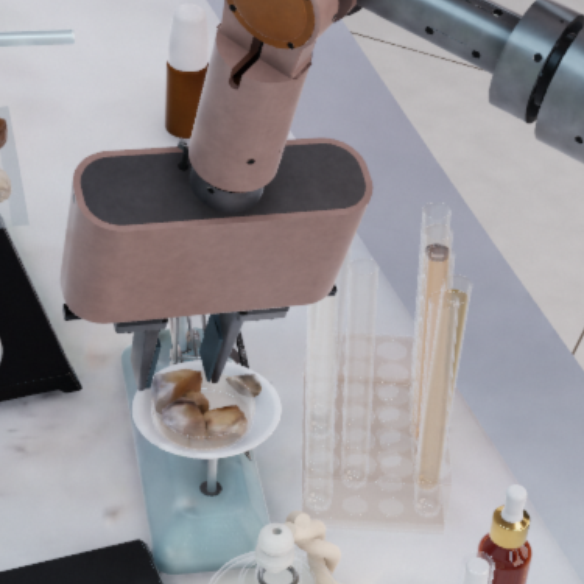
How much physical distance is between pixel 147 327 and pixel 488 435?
0.304 metres

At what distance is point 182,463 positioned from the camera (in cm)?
108.7

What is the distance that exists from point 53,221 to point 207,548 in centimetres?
34.9

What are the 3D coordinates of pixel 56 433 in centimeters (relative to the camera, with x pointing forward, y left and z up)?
(114.6, 14.5, -8.8)

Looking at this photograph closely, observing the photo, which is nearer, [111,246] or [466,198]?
[111,246]

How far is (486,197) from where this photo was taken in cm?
272.2

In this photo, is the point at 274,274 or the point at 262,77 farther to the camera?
the point at 274,274

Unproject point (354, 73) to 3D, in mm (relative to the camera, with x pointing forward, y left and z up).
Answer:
(1526, -51, 180)

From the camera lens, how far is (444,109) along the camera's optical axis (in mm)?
2904

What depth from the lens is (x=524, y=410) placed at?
3.934ft

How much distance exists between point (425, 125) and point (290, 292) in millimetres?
1942

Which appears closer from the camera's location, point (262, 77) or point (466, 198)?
point (262, 77)

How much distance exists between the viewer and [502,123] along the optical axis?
9.461 feet

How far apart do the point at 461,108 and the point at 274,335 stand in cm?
172.9

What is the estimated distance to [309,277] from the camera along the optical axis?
94.4 centimetres

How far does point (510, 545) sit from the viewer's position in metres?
1.001

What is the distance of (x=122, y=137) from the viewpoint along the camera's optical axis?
140.9 cm
